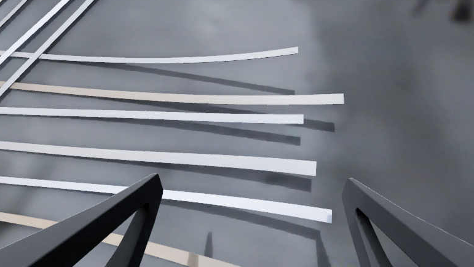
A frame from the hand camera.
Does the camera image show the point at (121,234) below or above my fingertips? Below
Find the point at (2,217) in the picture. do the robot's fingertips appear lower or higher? Higher
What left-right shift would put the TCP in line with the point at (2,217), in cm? Left by 25.2 cm
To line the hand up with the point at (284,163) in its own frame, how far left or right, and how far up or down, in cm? Right by 3.0 cm and down by 3.9 cm
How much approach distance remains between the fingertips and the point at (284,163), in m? 0.065 m
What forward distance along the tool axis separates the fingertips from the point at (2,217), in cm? 4.3 cm
